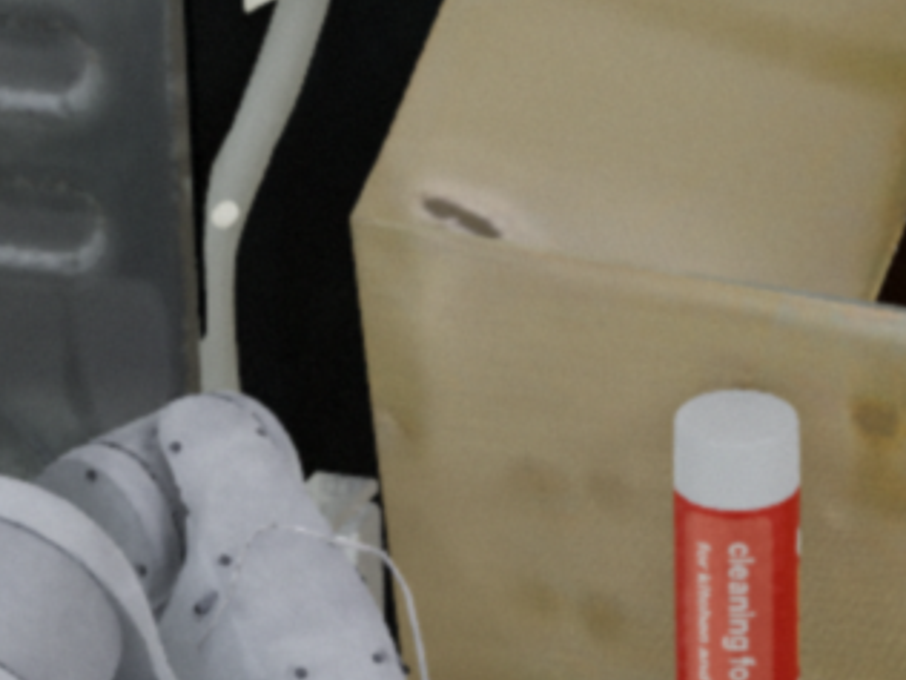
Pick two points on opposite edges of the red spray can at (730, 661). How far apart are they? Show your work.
Physical size ≈ 5.8 cm
Edge pixels: (677, 661), (799, 661)
Apparent size = 799 − 677 = 122 px
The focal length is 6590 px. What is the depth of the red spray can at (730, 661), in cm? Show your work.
Distance = focal length × physical size ÷ apparent size = 6590 × 5.8 ÷ 122 = 313.3 cm
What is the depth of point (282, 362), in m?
3.723
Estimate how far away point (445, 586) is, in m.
3.291
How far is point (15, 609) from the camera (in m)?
2.526
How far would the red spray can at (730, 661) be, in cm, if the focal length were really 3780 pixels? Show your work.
Distance = focal length × physical size ÷ apparent size = 3780 × 5.8 ÷ 122 = 179.7 cm
